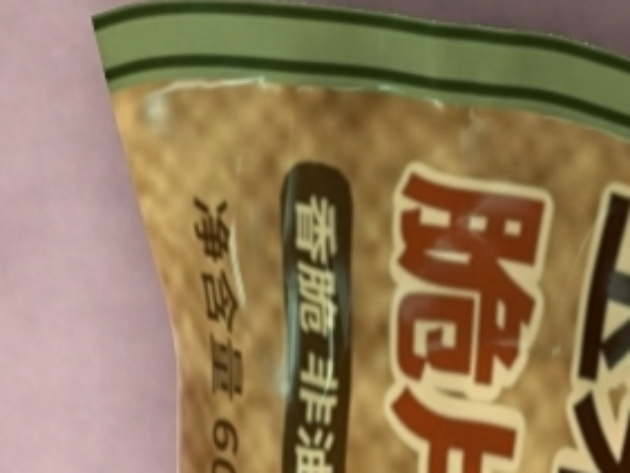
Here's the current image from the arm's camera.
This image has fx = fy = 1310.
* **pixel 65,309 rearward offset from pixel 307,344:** 2.2 inches
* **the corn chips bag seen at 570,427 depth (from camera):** 6.1 inches
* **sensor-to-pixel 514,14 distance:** 7.6 inches
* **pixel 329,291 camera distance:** 6.3 inches
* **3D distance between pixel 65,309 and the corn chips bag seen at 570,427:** 3.7 inches
